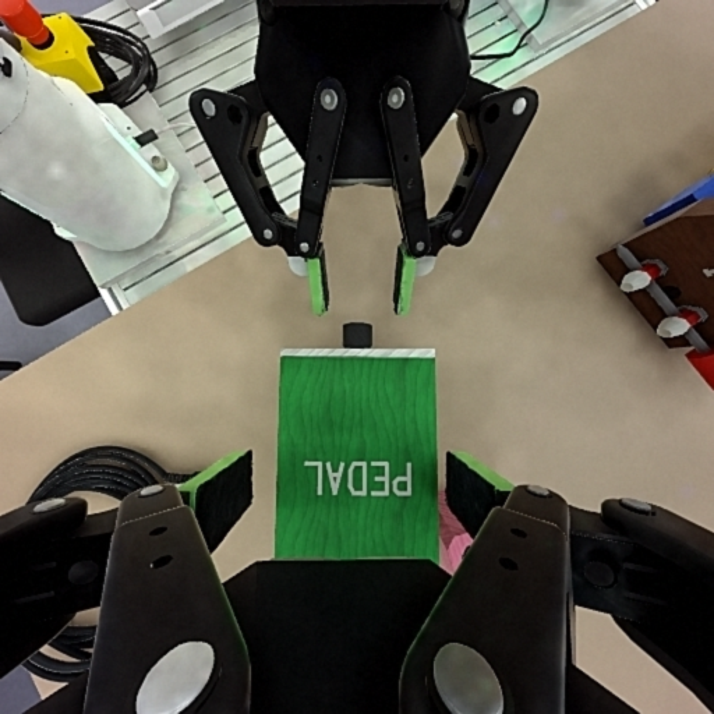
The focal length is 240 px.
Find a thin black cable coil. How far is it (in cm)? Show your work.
Pixel: (63, 480)
Edges: (111, 446), (114, 497)
Apparent size = sqrt((114 - 111)^2 + (497 - 446)^2) = 51 px
Real size ≈ 4.2 cm
Depth = focal length * real size / apparent size = 240 * 4.2 / 51 = 19.8 cm
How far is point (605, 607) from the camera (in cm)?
5.3
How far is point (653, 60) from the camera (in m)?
0.24
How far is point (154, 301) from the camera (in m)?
0.22
